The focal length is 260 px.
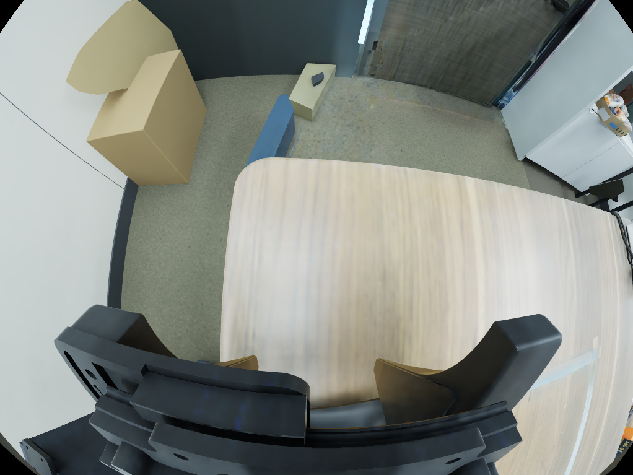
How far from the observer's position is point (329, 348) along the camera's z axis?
0.18 meters

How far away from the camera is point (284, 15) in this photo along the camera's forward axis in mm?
923

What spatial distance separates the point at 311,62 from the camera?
1.24 meters

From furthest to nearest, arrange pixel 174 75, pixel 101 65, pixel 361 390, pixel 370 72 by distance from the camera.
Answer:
pixel 370 72
pixel 174 75
pixel 101 65
pixel 361 390

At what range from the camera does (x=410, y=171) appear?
0.22 metres

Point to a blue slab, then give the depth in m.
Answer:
(277, 140), 0.910 m

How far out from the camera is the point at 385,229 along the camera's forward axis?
0.20m

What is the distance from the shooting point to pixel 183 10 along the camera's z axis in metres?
0.80

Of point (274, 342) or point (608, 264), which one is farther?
point (608, 264)

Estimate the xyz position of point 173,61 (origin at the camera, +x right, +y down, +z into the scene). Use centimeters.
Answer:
(-58.9, -72.2, 78.1)

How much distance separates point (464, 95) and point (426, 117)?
1.443 ft

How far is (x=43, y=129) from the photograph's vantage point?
17.90 inches

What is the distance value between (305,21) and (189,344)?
158.7 cm

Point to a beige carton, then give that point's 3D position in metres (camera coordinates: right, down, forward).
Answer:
[313,96], at (-0.014, -0.706, 1.168)

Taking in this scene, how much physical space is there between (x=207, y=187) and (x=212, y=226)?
0.643ft

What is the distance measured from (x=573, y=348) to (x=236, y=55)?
1682mm

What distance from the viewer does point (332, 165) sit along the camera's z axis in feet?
0.71

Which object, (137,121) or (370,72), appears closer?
(137,121)

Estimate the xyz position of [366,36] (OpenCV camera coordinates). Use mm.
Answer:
(258, -1028, 1037)
